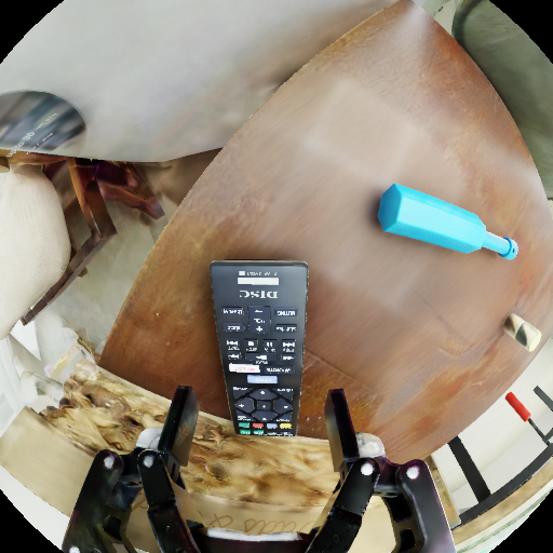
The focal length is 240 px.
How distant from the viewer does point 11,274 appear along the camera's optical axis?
20.8cm

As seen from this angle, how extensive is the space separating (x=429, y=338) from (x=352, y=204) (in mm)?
110

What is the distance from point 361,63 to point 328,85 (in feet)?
0.085

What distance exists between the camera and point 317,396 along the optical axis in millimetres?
158

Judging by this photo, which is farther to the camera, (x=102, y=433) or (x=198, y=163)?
(x=198, y=163)

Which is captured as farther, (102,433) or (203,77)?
(203,77)

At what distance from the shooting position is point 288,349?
0.119 metres

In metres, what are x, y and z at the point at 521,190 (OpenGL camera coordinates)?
(0.183, 0.064, -0.104)

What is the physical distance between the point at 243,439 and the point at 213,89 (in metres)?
0.345

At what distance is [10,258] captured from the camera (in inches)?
8.01

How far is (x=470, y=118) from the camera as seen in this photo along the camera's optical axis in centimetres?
9.1

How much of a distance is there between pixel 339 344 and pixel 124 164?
2.149ft

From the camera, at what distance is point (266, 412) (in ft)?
0.444

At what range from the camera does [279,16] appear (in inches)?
4.09

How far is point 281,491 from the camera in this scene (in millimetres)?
120

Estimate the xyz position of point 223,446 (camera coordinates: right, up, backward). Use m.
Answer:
(-0.038, -0.121, -0.138)

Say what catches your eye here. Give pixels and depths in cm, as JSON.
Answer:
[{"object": "small black remote", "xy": [264, 379], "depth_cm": 12.5}]
